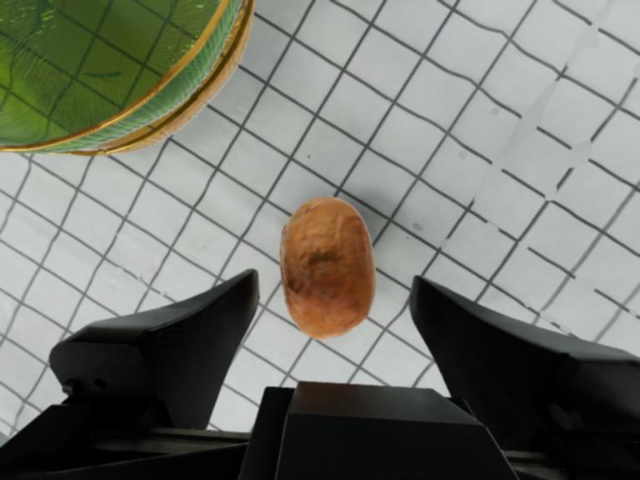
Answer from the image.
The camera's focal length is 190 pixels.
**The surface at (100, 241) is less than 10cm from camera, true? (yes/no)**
no

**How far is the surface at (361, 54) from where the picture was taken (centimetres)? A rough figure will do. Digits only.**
15

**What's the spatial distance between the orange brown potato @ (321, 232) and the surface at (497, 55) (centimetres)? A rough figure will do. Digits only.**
19

